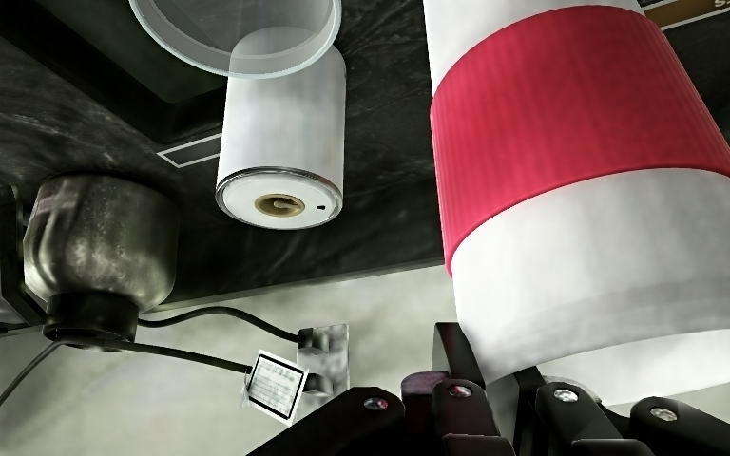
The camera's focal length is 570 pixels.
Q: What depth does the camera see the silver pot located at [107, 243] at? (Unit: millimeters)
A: Roughly 596 mm from the viewpoint.
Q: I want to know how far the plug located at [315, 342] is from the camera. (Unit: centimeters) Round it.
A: 61 cm from the camera.
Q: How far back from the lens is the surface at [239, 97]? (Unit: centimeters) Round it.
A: About 42 cm.
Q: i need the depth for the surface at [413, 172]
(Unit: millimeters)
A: About 636 mm.
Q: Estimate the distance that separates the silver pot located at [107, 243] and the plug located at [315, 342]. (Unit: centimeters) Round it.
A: It comes to 24 cm.
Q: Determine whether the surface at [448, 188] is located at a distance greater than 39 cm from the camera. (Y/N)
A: N
